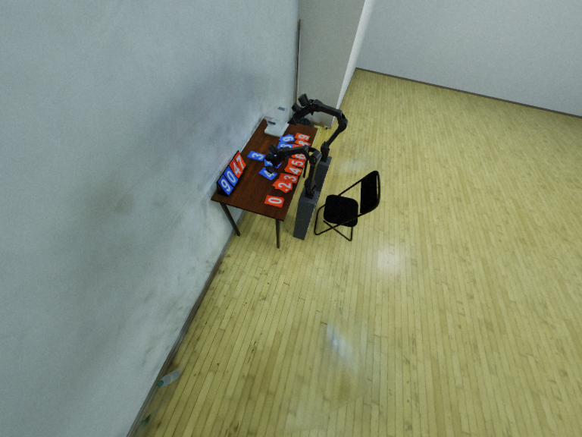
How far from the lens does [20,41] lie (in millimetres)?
430

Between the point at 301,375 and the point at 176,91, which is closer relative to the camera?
the point at 176,91

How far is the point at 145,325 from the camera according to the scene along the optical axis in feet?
3.540

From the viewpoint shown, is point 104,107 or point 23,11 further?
point 104,107

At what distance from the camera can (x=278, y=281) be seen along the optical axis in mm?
1778

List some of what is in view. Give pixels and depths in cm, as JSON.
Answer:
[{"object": "flip scoreboard", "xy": [236, 171], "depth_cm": 140.5}, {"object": "clear plastic container", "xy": [276, 115], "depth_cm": 180.5}, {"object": "chair", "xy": [348, 217], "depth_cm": 178.1}]

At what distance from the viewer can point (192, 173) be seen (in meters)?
1.121

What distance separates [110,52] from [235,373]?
2.026m

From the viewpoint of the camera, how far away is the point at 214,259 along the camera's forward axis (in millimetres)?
1741

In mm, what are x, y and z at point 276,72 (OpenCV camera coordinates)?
(-161, -1680, 1970)

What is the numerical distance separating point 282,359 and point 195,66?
2155 mm

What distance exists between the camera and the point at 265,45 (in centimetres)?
157.1

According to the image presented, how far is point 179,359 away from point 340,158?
9.999ft

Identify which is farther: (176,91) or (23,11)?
(176,91)

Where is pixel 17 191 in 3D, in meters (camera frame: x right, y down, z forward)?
(-0.775, -0.076, 0.484)

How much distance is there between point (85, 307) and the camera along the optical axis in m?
0.728

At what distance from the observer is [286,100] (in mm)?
2592

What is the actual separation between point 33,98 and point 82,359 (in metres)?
1.041
